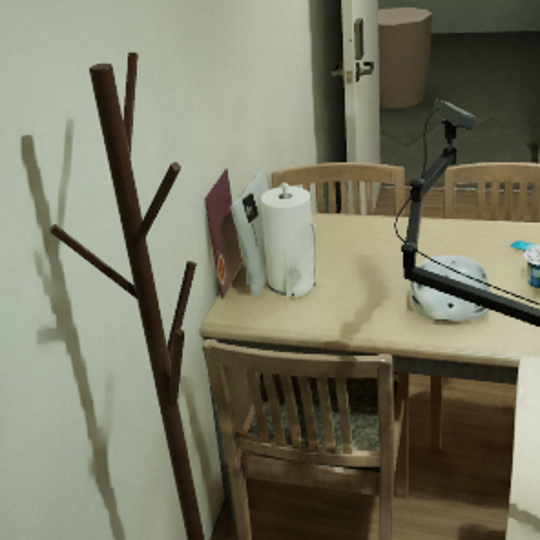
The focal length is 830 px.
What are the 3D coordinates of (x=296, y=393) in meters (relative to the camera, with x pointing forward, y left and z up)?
(2.580, -0.078, -0.377)

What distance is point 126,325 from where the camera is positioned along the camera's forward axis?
183.9 cm

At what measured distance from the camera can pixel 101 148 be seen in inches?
65.37

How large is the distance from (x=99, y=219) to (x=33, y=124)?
318 mm

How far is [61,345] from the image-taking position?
5.053 feet

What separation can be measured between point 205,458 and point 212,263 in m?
0.58

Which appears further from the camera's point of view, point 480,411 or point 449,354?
point 480,411

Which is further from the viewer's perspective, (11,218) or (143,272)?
(143,272)

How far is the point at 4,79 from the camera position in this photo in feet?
4.26

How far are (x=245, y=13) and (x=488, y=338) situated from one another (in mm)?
1254

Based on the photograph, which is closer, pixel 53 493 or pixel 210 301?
pixel 53 493

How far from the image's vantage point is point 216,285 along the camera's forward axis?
247.9cm

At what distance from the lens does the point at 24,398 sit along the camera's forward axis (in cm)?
142.0

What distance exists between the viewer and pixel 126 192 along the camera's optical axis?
1373mm

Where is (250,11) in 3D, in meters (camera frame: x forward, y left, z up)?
(2.693, 0.064, 0.843)

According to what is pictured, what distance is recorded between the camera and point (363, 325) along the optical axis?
7.535 feet

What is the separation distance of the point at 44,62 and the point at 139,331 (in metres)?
0.71
